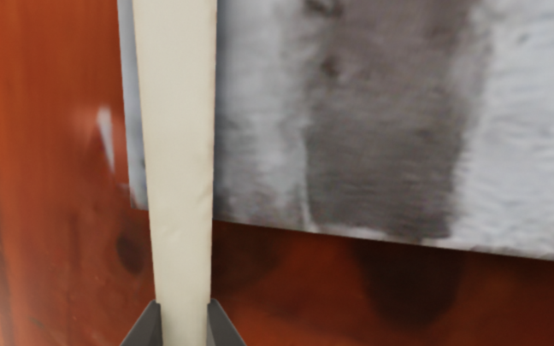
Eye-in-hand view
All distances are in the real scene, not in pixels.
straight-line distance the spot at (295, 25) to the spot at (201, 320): 3.2 inches.
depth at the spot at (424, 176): 3.2 inches.
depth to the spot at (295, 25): 3.0 inches.
